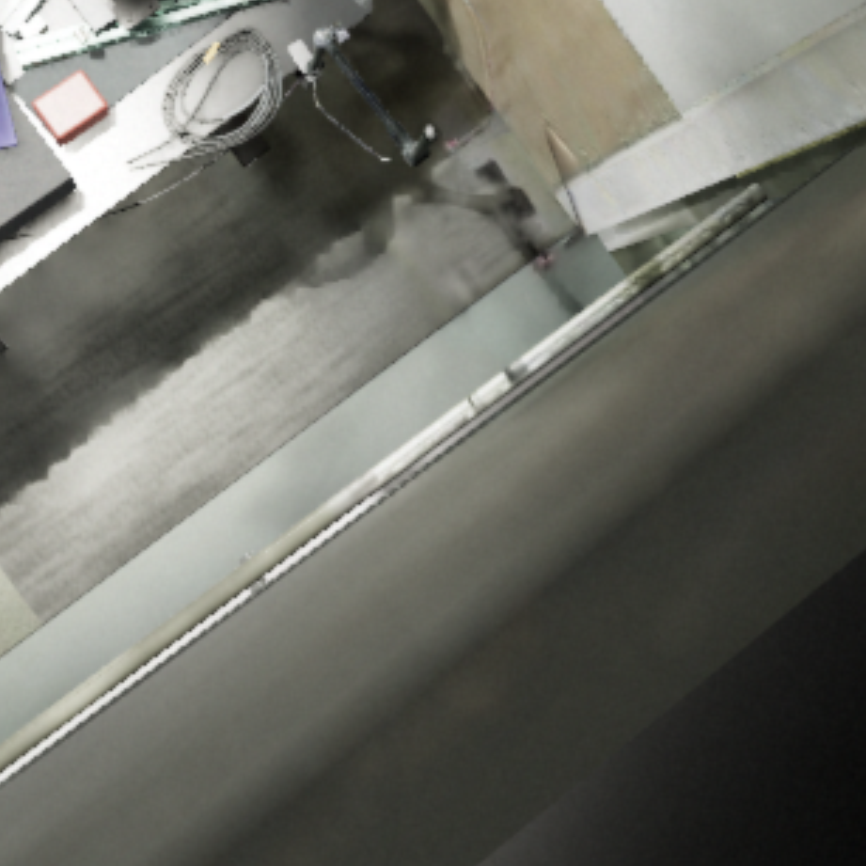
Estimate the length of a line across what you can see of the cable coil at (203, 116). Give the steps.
Physical size ≈ 14.9 cm
Edges: (177, 68), (221, 148)
Size in the image = √((221 − 177)² + (148 − 68)²) = 91 px
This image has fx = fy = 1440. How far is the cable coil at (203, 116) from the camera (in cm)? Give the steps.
Depth = focal length × physical size / size in the image = 1440 × 14.9 / 91 = 235.8 cm
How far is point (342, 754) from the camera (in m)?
1.01
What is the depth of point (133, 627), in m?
3.15
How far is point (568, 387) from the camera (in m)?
1.78
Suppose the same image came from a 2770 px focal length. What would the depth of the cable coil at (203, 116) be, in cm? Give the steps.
Depth = focal length × physical size / size in the image = 2770 × 14.9 / 91 = 453.5 cm
